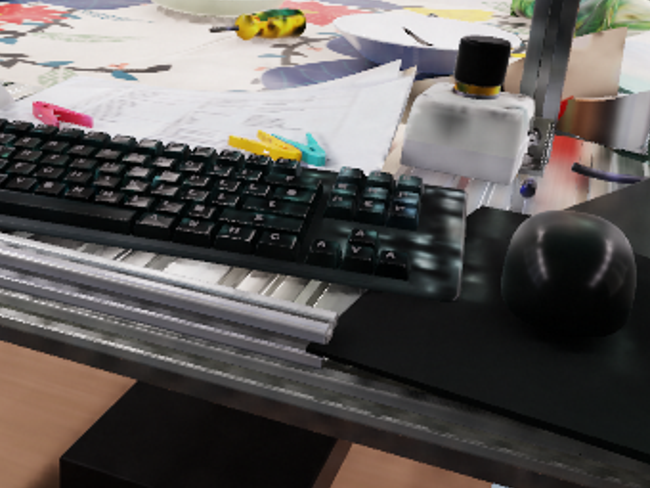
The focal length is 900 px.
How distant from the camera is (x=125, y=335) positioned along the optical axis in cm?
41.8

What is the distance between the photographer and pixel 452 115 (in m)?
0.62

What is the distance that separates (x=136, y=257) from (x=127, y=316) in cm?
5.5

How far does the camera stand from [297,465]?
136.9 centimetres

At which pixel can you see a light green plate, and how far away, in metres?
(203,4), 1.103 metres

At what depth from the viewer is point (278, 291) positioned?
441 millimetres

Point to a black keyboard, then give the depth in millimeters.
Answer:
(280, 215), 487 millimeters

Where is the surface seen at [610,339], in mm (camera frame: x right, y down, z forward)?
(127, 42, 418)

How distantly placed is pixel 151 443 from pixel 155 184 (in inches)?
37.21

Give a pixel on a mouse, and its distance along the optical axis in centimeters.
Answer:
(576, 278), 40.0 centimeters

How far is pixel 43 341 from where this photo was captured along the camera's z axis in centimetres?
51.3

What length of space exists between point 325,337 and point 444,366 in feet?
0.17

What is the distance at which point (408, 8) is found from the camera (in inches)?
54.73

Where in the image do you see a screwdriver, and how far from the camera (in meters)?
(255, 23), 0.998 meters

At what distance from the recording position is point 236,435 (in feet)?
4.66

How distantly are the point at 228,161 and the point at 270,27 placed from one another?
0.51m

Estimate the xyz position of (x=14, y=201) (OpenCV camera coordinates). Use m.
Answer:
(-0.167, -0.023, 0.473)

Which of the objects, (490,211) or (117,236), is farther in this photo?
(490,211)

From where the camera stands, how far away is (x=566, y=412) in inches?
14.26
